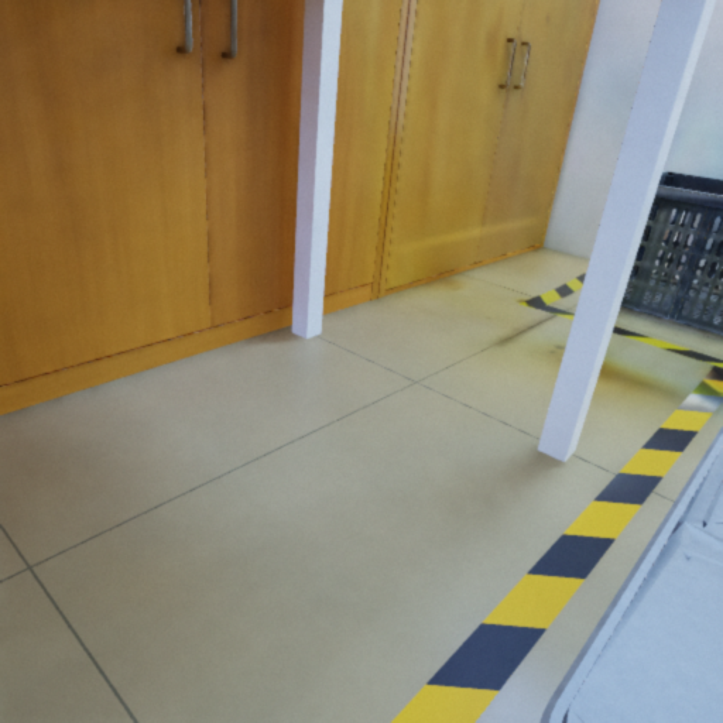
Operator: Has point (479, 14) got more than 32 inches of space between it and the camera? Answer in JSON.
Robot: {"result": true}
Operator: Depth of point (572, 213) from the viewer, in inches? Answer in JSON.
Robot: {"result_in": 69.6}
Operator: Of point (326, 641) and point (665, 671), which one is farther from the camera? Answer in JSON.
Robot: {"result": "point (326, 641)"}
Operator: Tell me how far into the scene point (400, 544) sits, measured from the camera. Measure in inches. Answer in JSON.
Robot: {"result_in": 23.5}
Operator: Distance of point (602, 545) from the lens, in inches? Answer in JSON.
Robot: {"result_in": 24.4}
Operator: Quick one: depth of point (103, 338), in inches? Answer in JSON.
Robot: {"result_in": 31.7}
